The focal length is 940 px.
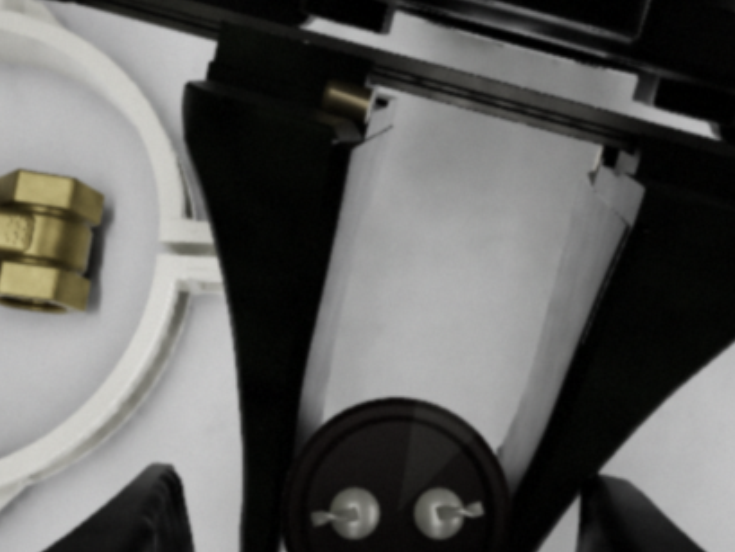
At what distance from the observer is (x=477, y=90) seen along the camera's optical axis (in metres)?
0.13

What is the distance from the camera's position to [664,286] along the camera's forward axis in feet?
0.37

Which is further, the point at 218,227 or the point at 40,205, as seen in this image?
the point at 40,205

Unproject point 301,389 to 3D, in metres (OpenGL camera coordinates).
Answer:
(-0.009, -0.016, -0.130)

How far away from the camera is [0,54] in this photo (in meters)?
0.26

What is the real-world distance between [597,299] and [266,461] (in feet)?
0.17

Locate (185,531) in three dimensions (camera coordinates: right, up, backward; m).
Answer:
(-0.024, -0.033, -0.123)

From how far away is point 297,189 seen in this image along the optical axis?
0.377 ft

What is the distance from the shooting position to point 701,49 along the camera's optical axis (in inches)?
4.13

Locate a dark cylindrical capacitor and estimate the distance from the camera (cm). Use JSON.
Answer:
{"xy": [380, 477], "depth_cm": 11.6}

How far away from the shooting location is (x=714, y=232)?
0.11m

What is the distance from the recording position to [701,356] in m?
0.12

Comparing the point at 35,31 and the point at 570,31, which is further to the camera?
the point at 35,31

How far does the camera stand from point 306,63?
127 millimetres

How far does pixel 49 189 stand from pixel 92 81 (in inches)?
1.48

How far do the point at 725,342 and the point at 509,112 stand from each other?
42 mm

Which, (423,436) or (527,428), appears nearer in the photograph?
(423,436)

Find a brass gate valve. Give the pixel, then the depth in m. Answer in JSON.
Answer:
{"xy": [40, 229], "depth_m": 0.229}
